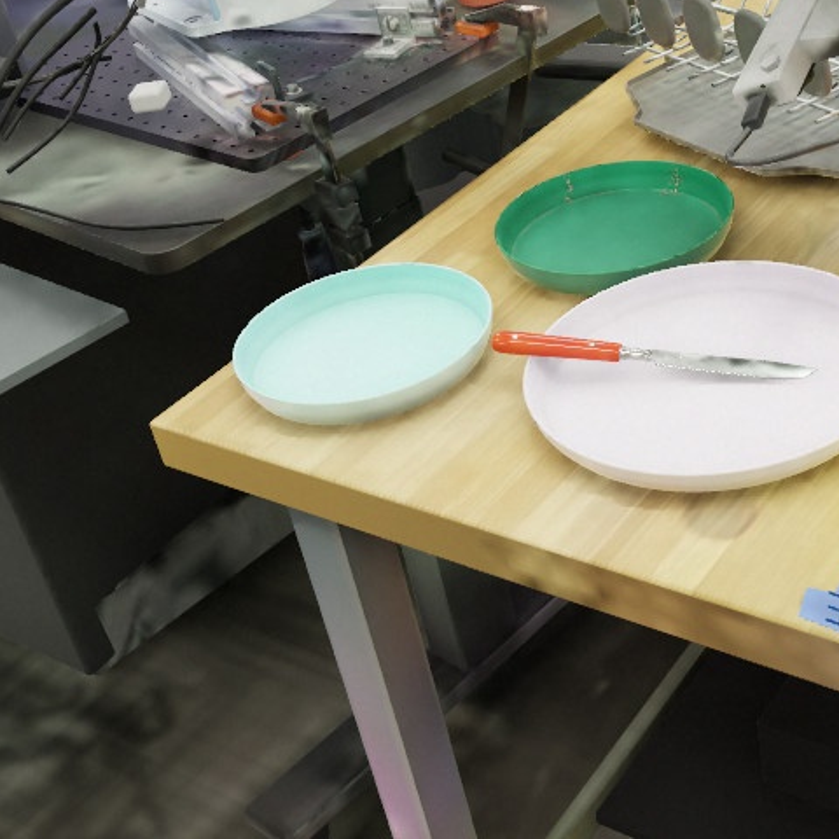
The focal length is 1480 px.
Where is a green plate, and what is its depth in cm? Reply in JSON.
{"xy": [553, 221], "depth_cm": 118.2}
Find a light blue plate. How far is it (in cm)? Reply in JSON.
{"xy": [388, 313], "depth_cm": 109.5}
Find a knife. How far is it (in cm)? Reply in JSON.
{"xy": [523, 343], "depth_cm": 97.2}
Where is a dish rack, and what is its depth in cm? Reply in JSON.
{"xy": [707, 102], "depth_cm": 129.2}
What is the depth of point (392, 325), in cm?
107.9
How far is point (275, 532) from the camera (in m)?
2.027
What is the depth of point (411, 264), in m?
1.110
